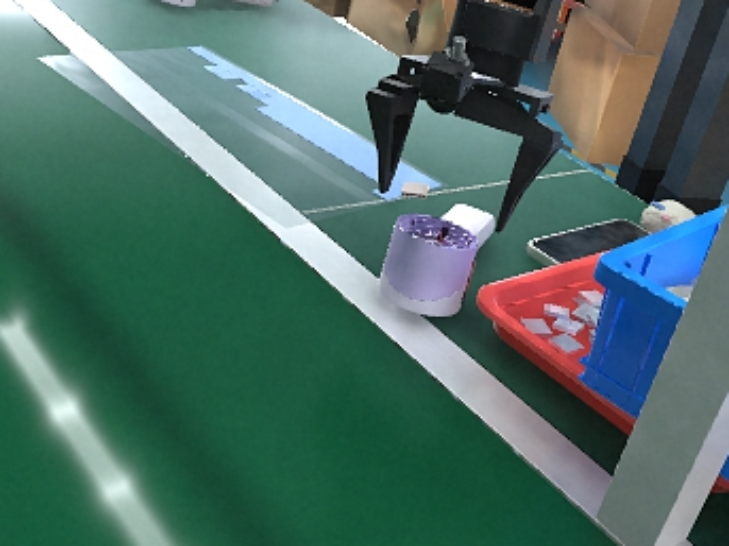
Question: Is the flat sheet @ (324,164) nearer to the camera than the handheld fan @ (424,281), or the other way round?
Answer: handheld fan

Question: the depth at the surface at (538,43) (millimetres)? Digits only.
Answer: 615

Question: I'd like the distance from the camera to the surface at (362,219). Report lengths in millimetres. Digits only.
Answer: 825

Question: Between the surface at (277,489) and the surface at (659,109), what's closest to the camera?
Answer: surface at (277,489)

